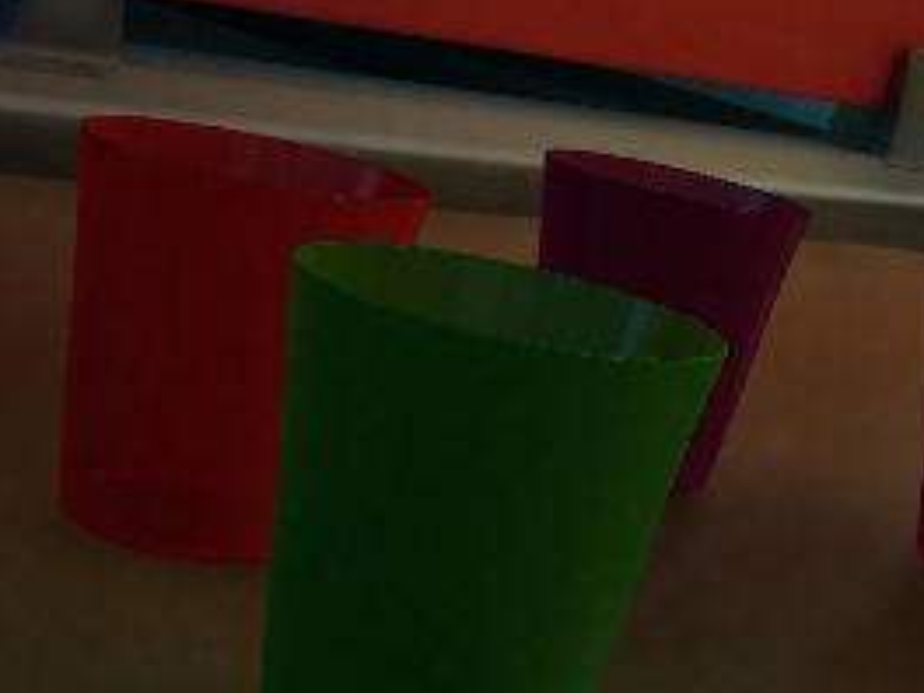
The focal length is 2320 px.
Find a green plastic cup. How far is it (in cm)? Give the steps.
Pixel: (446, 561)
Edge pixels: (280, 463), (668, 492)
Size in the image = sqrt((668 - 280)**2 + (492 - 463)**2) = 389 px
Actual size ~ 6.5 cm
Depth = focal length * actual size / size in the image = 2320 * 6.5 / 389 = 38.8 cm
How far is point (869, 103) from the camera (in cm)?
141.4
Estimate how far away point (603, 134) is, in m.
1.212
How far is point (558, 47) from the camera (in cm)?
119.9
